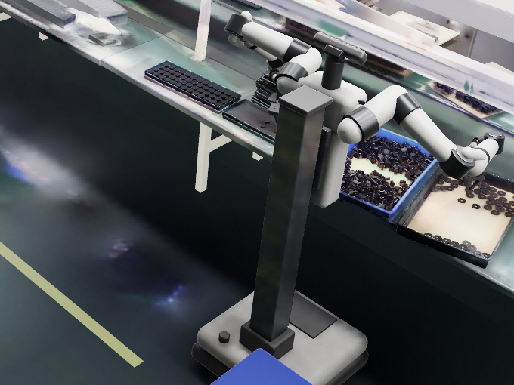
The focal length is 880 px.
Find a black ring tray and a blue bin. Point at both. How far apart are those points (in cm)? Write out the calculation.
Black ring tray: at (448, 223), depth ≈ 292.9 cm
Blue bin: at (371, 209), depth ≈ 295.1 cm
Offset in the image plane ≈ 25.7 cm
Depth offset = 295.1 - 292.9 = 2.2 cm
Total distance = √(offset in the image plane² + depth offset²) = √(25.7² + 2.2²) = 25.8 cm
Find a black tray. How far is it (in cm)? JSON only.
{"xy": [239, 95], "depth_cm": 350.2}
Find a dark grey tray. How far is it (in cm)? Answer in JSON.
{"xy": [248, 111], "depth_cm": 342.9}
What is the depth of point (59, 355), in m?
3.343
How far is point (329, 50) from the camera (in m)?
2.598
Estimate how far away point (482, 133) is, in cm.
342.8
